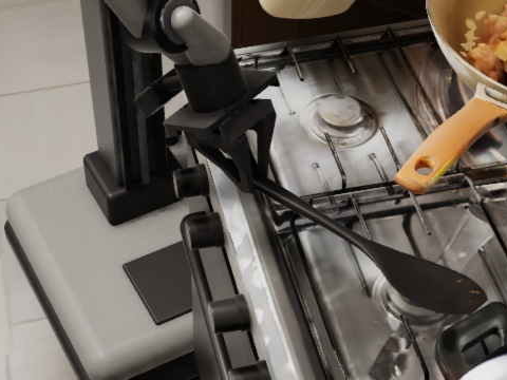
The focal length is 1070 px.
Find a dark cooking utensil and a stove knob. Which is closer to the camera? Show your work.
Dark cooking utensil: pixel (413, 281), depth ~ 96.0 cm
Stove knob: pixel (221, 314), depth ~ 112.7 cm
Comparison: 96.0 < 112.7
Answer: dark cooking utensil
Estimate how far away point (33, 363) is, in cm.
205.7
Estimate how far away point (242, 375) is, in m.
1.075
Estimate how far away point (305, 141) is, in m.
1.204
